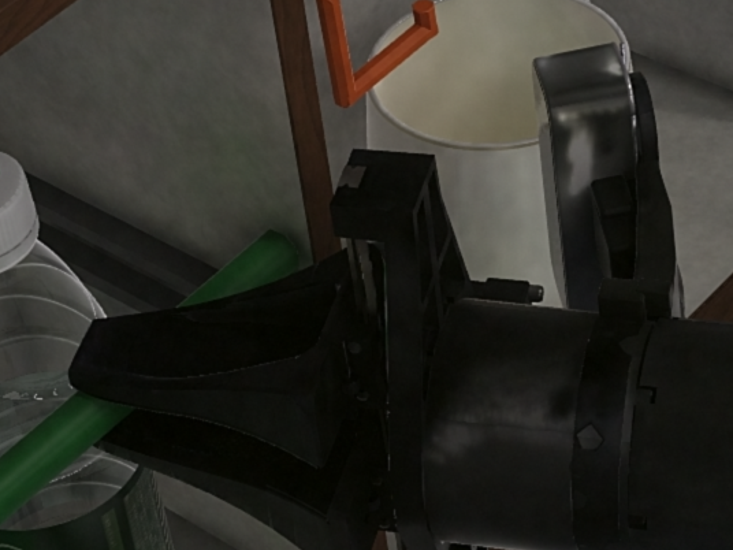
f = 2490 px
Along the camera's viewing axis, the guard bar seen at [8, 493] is 57.6 centimetres out.
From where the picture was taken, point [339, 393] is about 56.8 centimetres away.
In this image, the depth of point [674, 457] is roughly 54.0 centimetres.
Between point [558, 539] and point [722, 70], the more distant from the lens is point [722, 70].
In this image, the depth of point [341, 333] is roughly 56.1 centimetres.
